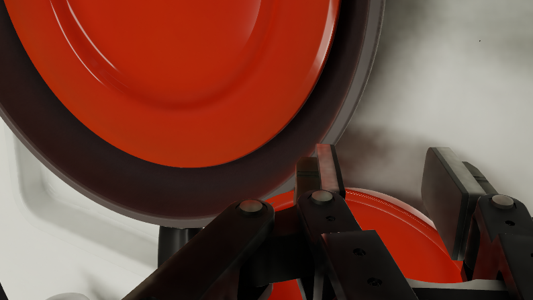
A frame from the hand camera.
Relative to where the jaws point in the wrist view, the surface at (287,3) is 4.6 centimeters up.
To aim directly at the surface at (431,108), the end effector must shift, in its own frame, down.
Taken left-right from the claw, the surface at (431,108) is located 4.8 centimeters to the right.
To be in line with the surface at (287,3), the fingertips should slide 3.4 centimeters to the left.
